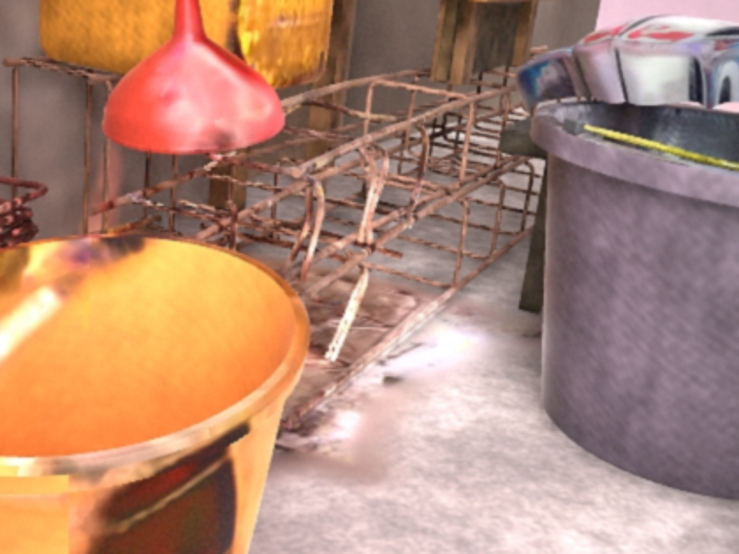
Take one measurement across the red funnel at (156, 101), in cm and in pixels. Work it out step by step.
Physical size ≈ 12.1 cm
Edges: (105, 136), (230, 51)
Apparent size = √((230 − 105)² + (136 − 51)²) = 151 px
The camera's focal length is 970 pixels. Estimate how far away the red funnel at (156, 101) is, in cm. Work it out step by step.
Distance = focal length × physical size ÷ apparent size = 970 × 12.1 ÷ 151 = 77.7 cm
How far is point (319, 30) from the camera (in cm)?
98.0
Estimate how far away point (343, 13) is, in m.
1.509
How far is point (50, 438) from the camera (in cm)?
57.9
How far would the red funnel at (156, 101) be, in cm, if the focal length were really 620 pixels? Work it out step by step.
Distance = focal length × physical size ÷ apparent size = 620 × 12.1 ÷ 151 = 49.7 cm
